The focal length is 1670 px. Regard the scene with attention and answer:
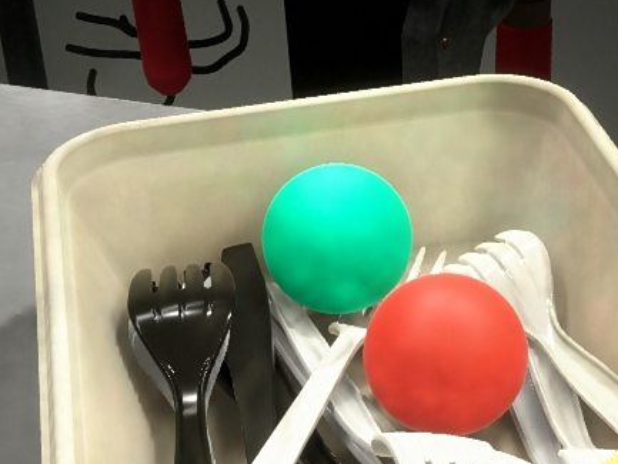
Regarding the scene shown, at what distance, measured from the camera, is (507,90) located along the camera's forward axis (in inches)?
18.57

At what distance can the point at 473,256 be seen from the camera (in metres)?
0.450

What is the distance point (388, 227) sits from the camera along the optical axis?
43.1 centimetres

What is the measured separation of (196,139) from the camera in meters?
0.466

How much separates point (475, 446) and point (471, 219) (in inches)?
5.13

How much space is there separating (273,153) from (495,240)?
0.223 feet

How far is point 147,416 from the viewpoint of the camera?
41.1cm

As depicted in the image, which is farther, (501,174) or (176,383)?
(501,174)

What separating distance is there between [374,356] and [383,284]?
4.2 cm

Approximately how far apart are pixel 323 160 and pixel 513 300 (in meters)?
0.074

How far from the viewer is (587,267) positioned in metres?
0.428

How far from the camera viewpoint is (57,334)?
0.372 meters

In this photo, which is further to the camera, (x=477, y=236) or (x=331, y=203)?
(x=477, y=236)

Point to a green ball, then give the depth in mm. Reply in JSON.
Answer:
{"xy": [323, 224], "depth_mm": 427}

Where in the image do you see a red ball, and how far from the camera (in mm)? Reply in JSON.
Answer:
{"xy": [436, 346], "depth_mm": 386}

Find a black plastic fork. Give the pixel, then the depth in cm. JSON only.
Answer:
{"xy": [181, 321], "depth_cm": 41.3}

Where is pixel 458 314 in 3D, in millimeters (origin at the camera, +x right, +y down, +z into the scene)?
(35, 19, 389)

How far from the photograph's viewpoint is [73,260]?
42.1cm

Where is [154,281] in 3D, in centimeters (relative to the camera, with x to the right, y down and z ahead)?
(-4.3, 1.4, 46.6)
